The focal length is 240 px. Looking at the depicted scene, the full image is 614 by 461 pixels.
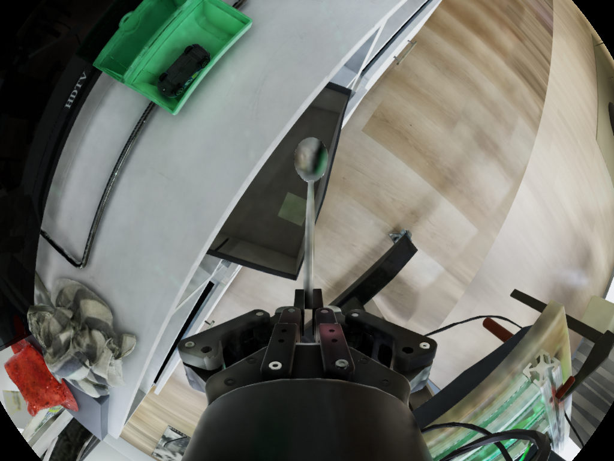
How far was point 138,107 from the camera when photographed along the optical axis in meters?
0.229

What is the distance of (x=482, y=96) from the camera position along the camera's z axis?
2.567 feet

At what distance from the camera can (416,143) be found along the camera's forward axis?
81.7 cm

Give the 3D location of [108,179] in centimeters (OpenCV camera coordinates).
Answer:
(-26.4, -6.7, 24.1)

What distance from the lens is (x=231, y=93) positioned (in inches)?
9.14

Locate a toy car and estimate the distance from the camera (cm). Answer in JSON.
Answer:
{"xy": [192, 60], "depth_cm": 19.8}

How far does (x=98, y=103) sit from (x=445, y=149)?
1054mm

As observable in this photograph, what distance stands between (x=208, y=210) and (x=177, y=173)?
5.8 cm

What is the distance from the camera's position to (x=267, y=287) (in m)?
0.888

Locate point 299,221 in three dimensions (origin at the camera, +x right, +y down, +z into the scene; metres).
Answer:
(-0.014, -0.018, 0.456)

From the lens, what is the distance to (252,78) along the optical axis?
23.0 cm

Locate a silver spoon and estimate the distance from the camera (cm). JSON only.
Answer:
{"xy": [309, 161], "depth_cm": 23.2}

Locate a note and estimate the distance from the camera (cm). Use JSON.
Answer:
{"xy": [292, 207], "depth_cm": 45.2}

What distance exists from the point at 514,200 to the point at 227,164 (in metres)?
1.233

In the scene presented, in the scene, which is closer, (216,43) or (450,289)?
(216,43)

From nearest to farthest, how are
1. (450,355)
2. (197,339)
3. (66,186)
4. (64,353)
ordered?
(197,339), (64,353), (66,186), (450,355)

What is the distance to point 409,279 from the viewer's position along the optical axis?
0.890 meters

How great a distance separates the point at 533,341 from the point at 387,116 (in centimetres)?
84.2

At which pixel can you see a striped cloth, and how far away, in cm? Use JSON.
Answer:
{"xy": [86, 315], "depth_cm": 22.8}

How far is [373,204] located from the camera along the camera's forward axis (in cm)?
84.9
